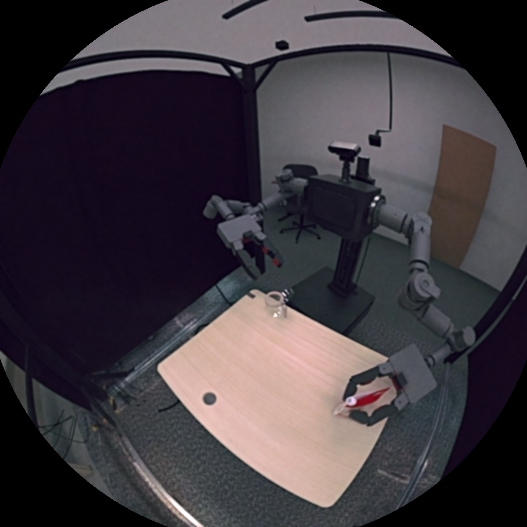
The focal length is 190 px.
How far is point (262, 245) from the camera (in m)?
0.856
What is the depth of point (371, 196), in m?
0.709
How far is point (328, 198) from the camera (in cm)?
83.1
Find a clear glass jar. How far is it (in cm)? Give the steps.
Pixel: (275, 311)
Opposite edges: (278, 317), (279, 292)
Apparent size = sqrt((279 - 278)**2 + (317 - 292)**2) = 25 px
True size ~ 11.0 cm
Distance from the camera = focal length * true size / apparent size = 190 * 11.0 / 25 = 83.6 cm
